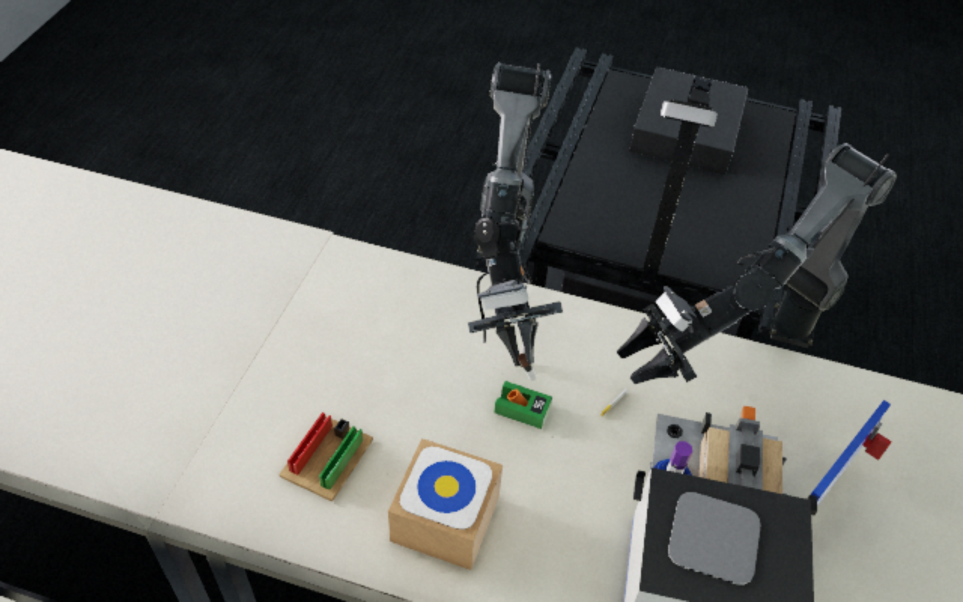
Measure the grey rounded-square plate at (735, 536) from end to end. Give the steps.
Actual size ≈ 12.2 cm
Endpoints: (672, 525), (756, 550)
Size in the image = √((756 - 672)² + (550 - 525)²) = 88 px
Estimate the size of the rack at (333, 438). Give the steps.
Actual size ≈ 13.6 cm
Endpoints: (305, 488), (348, 421)
Size in the image = √((348 - 305)² + (488 - 421)²) = 80 px
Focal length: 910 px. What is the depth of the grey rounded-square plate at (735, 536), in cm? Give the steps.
Depth = focal length × actual size / size in the image = 910 × 12.2 / 88 = 126.2 cm
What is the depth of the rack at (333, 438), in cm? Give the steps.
Depth = focal length × actual size / size in the image = 910 × 13.6 / 80 = 154.7 cm
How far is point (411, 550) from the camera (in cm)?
146.7
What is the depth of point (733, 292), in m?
1.44
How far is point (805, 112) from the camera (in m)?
2.28
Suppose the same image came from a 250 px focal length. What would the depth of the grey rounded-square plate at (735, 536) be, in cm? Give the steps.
Depth = focal length × actual size / size in the image = 250 × 12.2 / 88 = 34.7 cm
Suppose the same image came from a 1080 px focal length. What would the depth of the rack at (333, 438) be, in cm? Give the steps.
Depth = focal length × actual size / size in the image = 1080 × 13.6 / 80 = 183.6 cm
